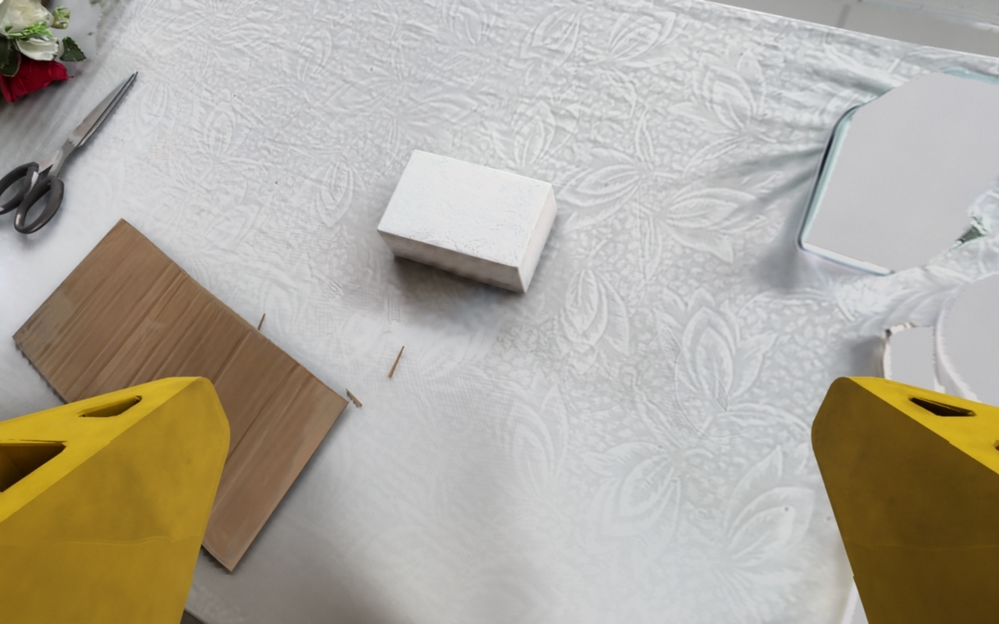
| the white block near (478,201) physical width | 71 mm |
| the white block near (478,201) longest visible dimension | 103 mm |
| farther from camera (the white block near (478,201) vs the scissors near (83,134)) | the scissors |
